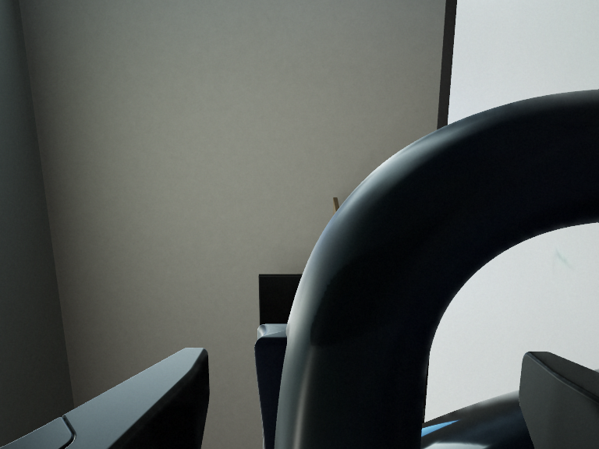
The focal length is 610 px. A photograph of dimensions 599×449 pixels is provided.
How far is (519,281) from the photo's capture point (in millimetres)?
562

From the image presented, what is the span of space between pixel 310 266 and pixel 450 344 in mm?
741

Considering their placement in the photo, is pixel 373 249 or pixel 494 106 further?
pixel 494 106

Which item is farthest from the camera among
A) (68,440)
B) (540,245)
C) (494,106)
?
(494,106)

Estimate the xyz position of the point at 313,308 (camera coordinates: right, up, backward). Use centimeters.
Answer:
(0.3, -1.6, -11.5)

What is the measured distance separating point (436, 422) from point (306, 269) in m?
0.058

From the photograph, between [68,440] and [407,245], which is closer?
[68,440]

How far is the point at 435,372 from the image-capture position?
90.9cm

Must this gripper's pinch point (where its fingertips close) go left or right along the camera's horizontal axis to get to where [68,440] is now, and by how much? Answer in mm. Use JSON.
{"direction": "left", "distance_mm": 38}

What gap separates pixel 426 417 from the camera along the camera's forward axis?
977 mm

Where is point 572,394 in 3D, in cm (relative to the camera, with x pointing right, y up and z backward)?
(4.0, -2.5, -8.9)

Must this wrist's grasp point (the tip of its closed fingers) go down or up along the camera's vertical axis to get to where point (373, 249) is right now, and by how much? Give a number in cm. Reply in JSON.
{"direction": "up", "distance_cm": 2.3}

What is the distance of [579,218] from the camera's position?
0.114m

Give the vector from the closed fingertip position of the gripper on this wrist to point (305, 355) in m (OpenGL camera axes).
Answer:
(-0.010, 0.003, -0.004)

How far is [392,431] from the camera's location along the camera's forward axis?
115 mm

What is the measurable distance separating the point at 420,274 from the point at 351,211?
1.8cm

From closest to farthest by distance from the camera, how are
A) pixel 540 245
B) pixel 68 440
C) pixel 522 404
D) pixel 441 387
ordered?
pixel 68 440
pixel 522 404
pixel 540 245
pixel 441 387

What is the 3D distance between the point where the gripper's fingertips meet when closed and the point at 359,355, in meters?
0.004

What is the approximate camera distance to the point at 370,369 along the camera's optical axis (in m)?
0.113

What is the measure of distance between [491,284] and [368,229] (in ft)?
1.862

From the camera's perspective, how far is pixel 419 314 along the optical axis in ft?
0.369

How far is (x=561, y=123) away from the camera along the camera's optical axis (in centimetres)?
10.9

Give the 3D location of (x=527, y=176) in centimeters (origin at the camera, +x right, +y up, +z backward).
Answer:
(4.1, 0.9, -10.9)

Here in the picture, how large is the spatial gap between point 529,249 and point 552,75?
0.149 metres

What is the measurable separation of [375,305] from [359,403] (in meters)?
0.019

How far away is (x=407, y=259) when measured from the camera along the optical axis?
0.361ft
